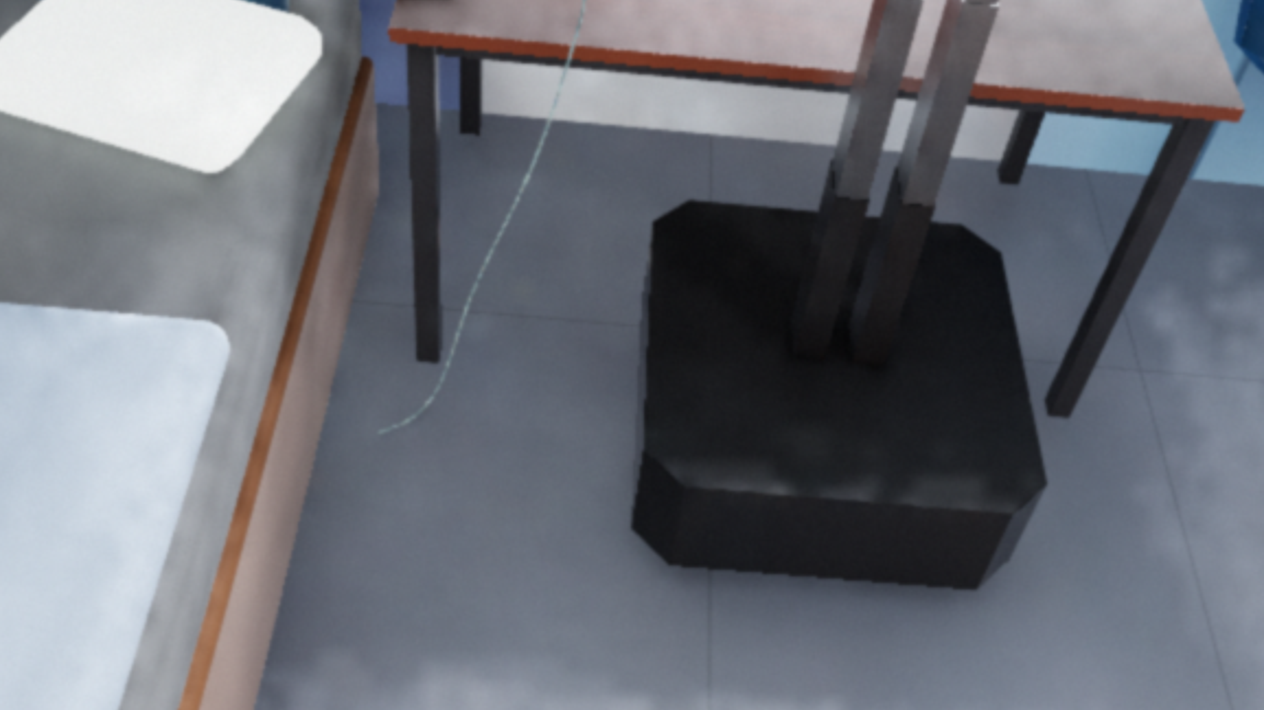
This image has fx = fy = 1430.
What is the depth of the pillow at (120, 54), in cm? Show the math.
True size: about 40.5 cm
Edge pixels: (17, 23), (282, 103)
Size in the image = sqrt((282 - 17)^2 + (103 - 23)^2) = 277 px
Depth = focal length * true size / size in the image = 1430 * 40.5 / 277 = 209.1 cm
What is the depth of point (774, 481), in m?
2.092
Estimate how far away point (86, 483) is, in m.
1.534
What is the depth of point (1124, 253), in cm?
225.5
